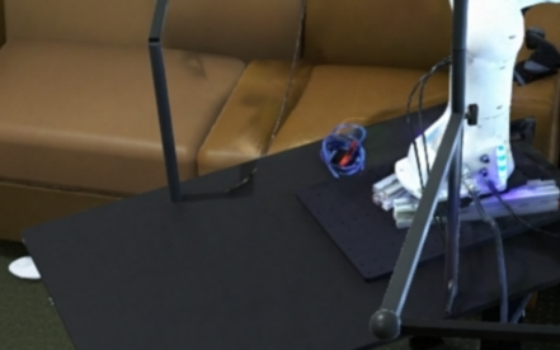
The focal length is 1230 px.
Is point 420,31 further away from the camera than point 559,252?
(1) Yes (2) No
(1) Yes
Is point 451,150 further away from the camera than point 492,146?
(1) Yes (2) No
(2) No
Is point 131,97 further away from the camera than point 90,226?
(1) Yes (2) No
(1) Yes
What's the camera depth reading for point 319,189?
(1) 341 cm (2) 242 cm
(2) 242 cm
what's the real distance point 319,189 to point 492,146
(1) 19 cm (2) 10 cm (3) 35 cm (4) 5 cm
(3) 35 cm
